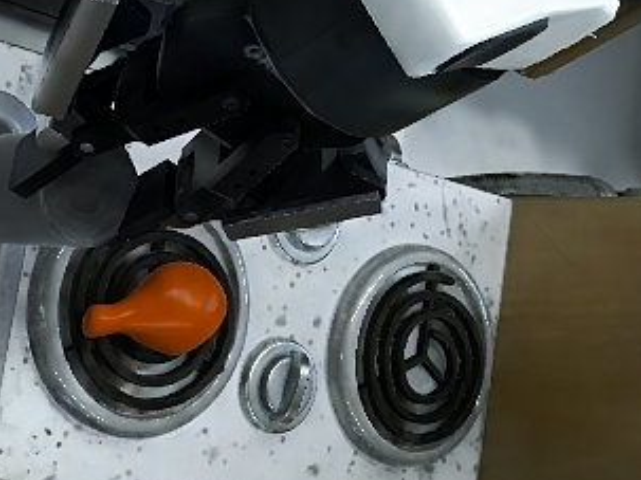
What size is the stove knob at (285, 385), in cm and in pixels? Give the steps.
Physical size ~ 3.6 cm
Edge pixels: (280, 355), (292, 420)
Size in the image = sqrt((292 - 280)**2 + (420 - 355)**2) = 66 px
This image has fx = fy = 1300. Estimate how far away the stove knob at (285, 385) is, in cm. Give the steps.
Depth = focal length * physical size / size in the image = 1300 * 3.6 / 66 = 70.9 cm
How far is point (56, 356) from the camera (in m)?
0.630
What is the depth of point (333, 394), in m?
0.748
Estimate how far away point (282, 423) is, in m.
0.713
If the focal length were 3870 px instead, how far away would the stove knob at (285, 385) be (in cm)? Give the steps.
Depth = focal length * physical size / size in the image = 3870 * 3.6 / 66 = 211.1 cm
